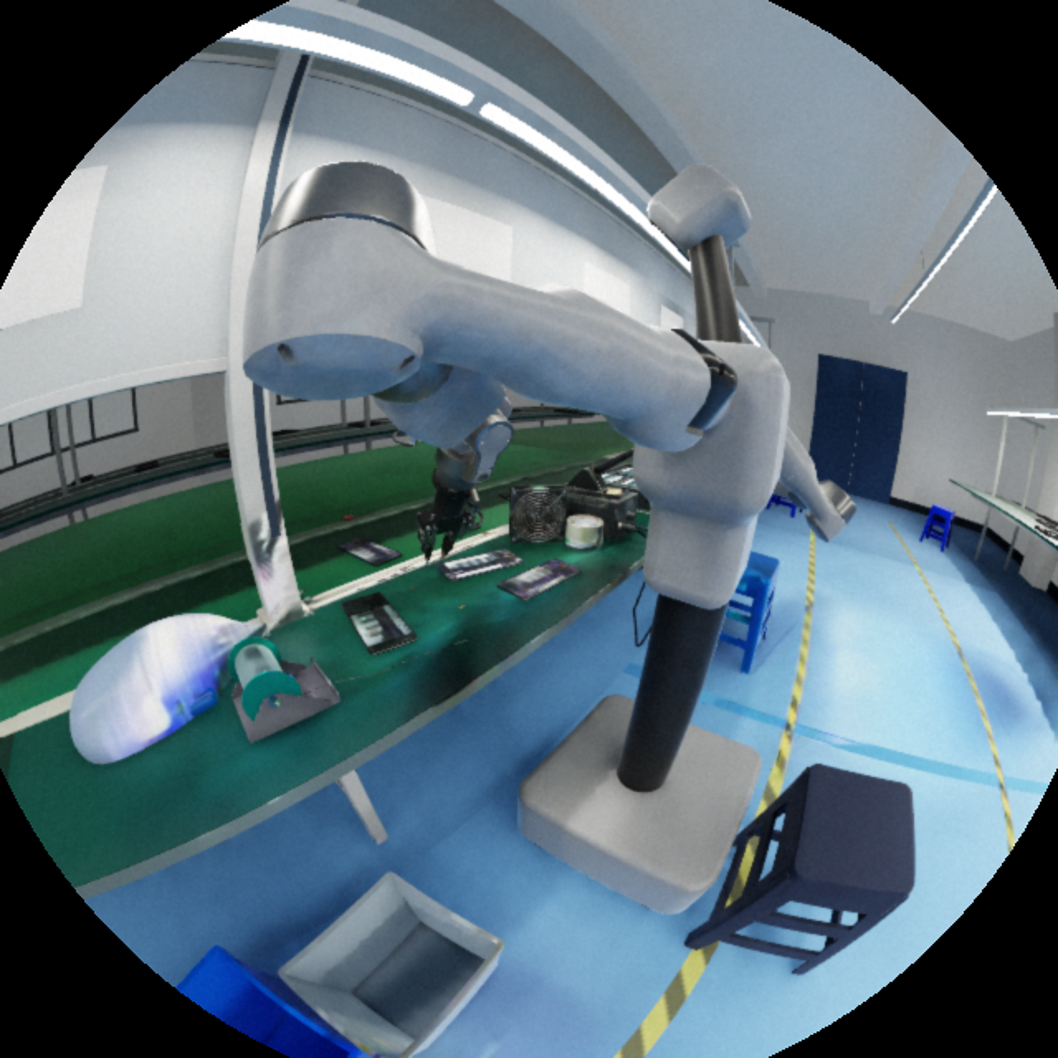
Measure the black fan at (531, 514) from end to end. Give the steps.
Physical size ≈ 13.3 cm
Opposite edges: (509, 514), (567, 514)
Apparent size = 567 - 509 = 58 px
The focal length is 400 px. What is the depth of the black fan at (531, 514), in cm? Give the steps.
Depth = focal length · physical size / apparent size = 400 · 13.3 / 58 = 91.7 cm
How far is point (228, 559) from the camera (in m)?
0.74
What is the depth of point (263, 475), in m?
0.47
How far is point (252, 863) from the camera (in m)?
0.64
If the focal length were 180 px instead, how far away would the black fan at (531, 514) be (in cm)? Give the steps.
Depth = focal length · physical size / apparent size = 180 · 13.3 / 58 = 41.3 cm
